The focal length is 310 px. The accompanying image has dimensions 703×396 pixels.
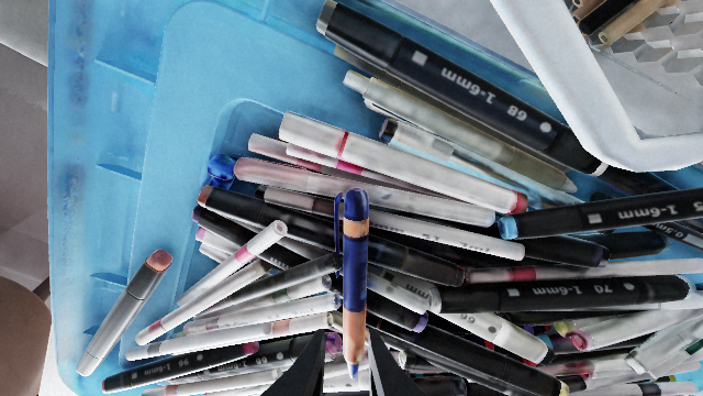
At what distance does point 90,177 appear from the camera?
180 mm

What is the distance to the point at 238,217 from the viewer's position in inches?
6.57

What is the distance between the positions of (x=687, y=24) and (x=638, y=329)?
0.170m

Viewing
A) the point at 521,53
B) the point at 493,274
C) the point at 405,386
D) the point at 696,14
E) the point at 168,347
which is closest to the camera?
the point at 405,386

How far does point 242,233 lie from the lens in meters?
0.181

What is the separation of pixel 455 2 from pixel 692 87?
0.096 meters

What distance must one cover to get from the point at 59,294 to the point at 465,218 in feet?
0.850

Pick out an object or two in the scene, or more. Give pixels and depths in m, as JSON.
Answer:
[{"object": "thick black marker", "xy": [360, 33], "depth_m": 0.132}]

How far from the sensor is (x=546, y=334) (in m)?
0.213

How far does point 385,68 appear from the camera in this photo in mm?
140

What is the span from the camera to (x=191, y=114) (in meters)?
0.162

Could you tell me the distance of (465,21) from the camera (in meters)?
0.153

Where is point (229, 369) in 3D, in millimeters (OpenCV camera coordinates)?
(-90, 125, 231)

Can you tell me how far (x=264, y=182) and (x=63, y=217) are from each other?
0.393ft

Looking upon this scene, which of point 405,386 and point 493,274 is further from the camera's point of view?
point 493,274

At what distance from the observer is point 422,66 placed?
0.447 feet

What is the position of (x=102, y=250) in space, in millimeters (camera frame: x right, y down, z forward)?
(-170, 36, 215)

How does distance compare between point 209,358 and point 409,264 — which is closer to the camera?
point 409,264
